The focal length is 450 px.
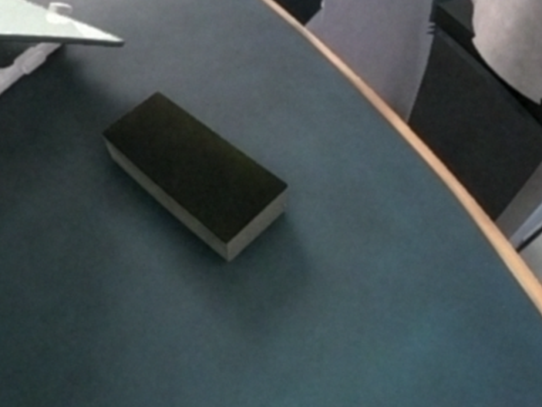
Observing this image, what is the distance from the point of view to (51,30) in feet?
0.839

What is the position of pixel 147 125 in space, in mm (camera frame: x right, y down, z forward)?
(-75, -48, 265)

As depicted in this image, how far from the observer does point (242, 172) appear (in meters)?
0.247

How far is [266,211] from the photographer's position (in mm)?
241

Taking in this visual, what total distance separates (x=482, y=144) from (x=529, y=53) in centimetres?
10.1

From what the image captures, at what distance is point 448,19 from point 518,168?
0.454ft

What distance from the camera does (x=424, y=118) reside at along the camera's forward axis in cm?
43.2

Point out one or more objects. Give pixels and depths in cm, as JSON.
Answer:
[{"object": "black block", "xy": [202, 195], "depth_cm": 23.9}, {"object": "white folding stand", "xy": [6, 80], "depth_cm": 31.6}]

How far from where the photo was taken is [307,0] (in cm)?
73.3

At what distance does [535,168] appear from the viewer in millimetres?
320

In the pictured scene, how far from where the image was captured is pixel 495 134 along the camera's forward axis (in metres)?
0.349

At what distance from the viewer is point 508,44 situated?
29.8 cm

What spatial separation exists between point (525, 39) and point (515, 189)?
0.129 m

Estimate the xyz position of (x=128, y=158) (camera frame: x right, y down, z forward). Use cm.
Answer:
(-8.2, -2.6, 25.2)
